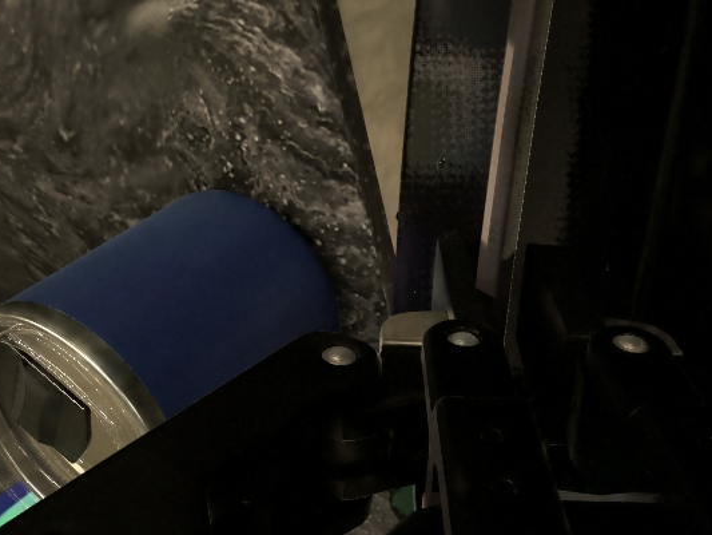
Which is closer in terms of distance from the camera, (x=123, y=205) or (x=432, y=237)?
(x=432, y=237)

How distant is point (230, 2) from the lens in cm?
28.5

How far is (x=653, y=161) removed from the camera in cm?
26.3

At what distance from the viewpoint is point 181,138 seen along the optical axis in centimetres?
32.7

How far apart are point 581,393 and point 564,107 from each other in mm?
111

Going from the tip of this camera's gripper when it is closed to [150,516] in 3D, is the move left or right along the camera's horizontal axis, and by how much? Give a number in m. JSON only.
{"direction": "left", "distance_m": 0.049}

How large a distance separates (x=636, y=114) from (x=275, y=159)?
4.85 inches

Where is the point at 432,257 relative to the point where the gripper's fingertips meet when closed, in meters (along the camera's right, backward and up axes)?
(-0.012, -0.011, 0.006)

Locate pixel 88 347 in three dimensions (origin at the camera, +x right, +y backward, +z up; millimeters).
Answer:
(-76, -247, -22)

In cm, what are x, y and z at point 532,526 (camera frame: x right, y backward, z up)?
(1.7, -8.5, -2.5)

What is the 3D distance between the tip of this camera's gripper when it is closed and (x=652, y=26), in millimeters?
110

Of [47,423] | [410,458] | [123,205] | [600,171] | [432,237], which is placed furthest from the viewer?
[123,205]

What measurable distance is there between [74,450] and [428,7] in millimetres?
187

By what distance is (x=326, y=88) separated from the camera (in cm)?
28.1

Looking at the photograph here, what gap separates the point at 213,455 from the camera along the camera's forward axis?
0.100 metres

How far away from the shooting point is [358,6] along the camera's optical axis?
296mm

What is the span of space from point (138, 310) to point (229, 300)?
3.1 centimetres

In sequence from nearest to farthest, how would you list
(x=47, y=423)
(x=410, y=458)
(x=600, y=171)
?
(x=410, y=458)
(x=600, y=171)
(x=47, y=423)

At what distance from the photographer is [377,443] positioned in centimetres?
12.5

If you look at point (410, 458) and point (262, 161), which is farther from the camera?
point (262, 161)

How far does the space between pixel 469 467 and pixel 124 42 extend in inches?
10.52

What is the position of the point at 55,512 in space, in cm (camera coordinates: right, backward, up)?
(-3.1, -9.1, -2.5)

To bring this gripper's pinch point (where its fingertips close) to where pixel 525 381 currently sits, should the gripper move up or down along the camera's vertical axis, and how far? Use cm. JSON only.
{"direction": "down", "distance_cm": 2.9}

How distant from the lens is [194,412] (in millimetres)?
108

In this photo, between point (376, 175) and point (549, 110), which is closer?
point (549, 110)

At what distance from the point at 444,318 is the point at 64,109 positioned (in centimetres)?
25.9

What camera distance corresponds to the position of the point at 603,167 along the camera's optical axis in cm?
24.2
